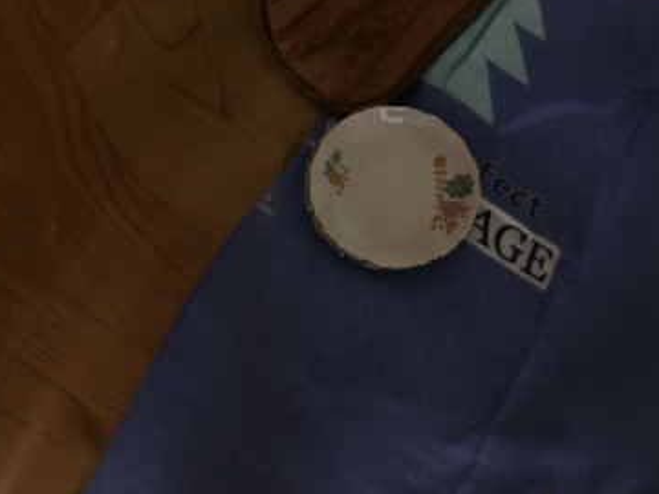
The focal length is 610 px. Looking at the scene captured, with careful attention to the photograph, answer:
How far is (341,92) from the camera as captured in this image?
17.20 inches

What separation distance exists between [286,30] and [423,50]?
0.110 metres

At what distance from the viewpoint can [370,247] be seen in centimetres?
39.5

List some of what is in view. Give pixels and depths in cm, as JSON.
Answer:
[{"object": "white floral plate", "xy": [410, 185], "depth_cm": 41.3}]

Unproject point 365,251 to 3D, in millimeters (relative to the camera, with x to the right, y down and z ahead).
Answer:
(23, 3, 390)

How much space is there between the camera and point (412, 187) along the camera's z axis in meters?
0.412

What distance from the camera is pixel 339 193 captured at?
0.408 metres

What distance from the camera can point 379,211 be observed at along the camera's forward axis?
16.04 inches

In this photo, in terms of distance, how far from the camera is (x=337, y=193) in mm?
408

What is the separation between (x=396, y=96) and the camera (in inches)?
17.40

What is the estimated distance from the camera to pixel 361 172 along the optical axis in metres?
0.414

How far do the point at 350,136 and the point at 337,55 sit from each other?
0.071 m

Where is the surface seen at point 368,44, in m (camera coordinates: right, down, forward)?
(0.028, -0.152, 0.444)
